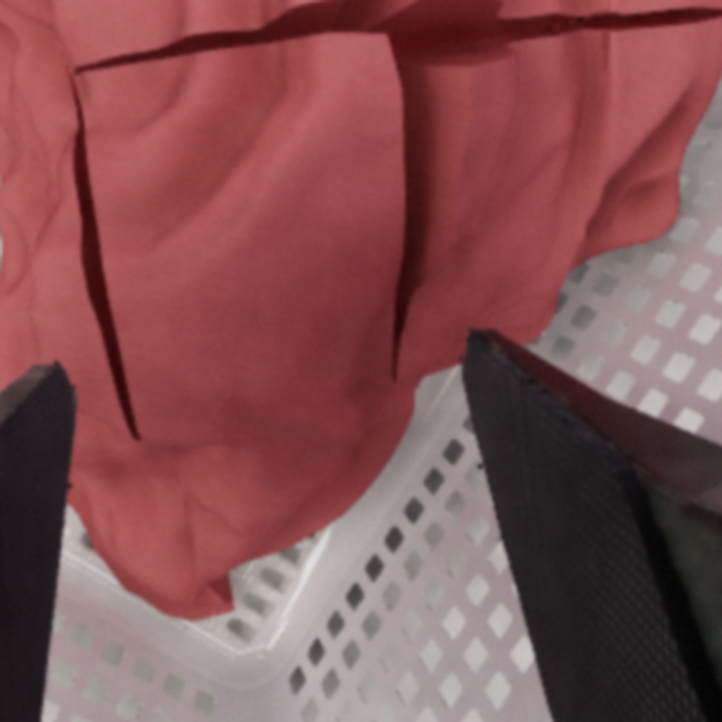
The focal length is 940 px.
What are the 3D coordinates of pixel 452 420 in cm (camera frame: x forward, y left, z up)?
(28.9, -2.7, -1.7)

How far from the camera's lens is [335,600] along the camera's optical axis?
0.294 m

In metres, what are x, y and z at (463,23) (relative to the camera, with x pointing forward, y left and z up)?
(0.196, -0.021, 0.071)

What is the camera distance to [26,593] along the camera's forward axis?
0.122m

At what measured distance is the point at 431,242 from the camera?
0.641 feet

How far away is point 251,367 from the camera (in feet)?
0.601

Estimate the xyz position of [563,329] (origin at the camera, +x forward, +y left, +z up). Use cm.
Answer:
(26.8, -5.6, 1.0)

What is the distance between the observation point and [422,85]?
0.185 m

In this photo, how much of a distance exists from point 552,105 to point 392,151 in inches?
1.96

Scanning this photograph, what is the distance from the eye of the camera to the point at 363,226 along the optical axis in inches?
7.15

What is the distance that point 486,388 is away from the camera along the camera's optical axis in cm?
14.3

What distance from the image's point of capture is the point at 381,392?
22.4 centimetres

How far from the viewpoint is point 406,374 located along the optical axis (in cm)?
22.4
